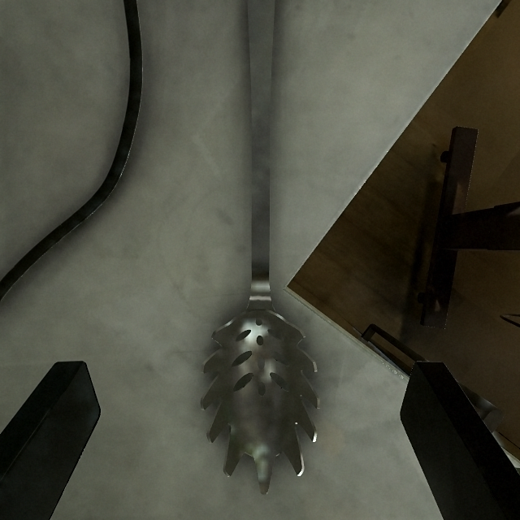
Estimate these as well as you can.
- Shift needed to aim at the power cord at pixel (130, 8), excluding any forward motion?
A. left: 6.3cm and up: 10.9cm
B. right: 6.3cm and up: 10.9cm
C. left: 6.3cm and down: 10.9cm
D. right: 6.3cm and down: 10.9cm
- A
- In which direction and by how much should the end effector translate sideways to align with the spot at (7, 284)?
A. left: 14.2cm
B. right: 14.2cm
- A
- How far does the steel pasta server at pixel (250, 426) sit from the gripper fingertips?
A. 6.5cm
B. 11.6cm
C. 20.7cm
D. 3.7cm
- B
- how far is the spot at (264, 354) away from the gripper tips
A. 5.3cm
B. 10.4cm
C. 20.7cm
D. 41.1cm
- B
- L/R offset to the spot at (261, 187) from the tips?
- right: 0.4cm
- Along the approach direction, how far must the gripper still advance to reach the power cord at pixel (130, 8)?
A. 13.2cm
B. 6.7cm
C. 26.0cm
D. 51.1cm
- A
